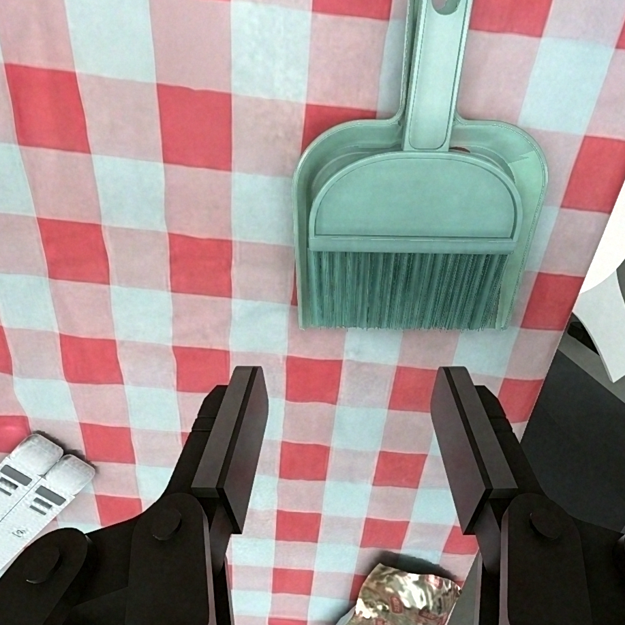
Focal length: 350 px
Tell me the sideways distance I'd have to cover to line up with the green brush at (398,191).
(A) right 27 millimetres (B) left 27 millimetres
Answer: (A) right 27 millimetres
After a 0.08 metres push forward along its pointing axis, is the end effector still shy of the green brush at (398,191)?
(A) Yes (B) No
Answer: (A) Yes
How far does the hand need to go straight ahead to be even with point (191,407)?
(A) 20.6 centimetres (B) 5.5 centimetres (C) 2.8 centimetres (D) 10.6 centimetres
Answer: (D) 10.6 centimetres
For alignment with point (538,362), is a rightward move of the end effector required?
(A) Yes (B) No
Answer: (A) Yes
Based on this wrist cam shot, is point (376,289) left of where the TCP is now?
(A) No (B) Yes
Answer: (A) No
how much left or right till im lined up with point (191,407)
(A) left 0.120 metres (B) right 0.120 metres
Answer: (A) left 0.120 metres
